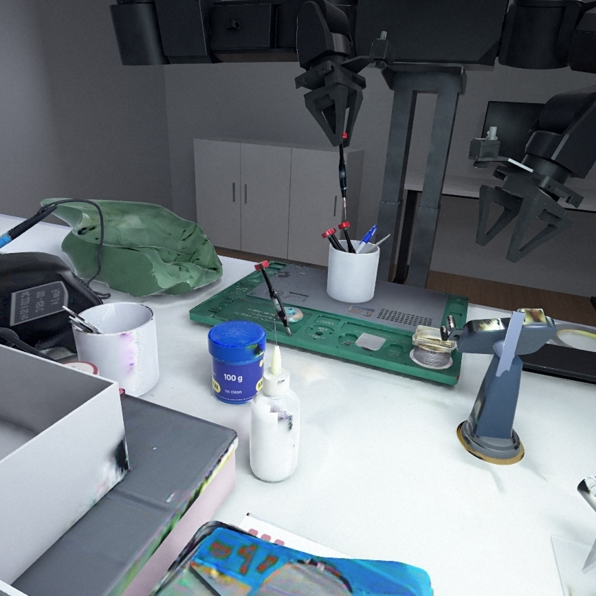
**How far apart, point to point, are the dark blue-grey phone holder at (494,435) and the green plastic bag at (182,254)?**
Straight line: 59.0 cm.

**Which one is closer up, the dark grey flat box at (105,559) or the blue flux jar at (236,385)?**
The dark grey flat box sits closer.

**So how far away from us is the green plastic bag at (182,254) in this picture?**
Depth: 78.8 cm.

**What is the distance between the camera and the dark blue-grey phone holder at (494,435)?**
It's about 42.9 cm away.

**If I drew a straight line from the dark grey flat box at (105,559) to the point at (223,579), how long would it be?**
It comes to 6.8 cm.

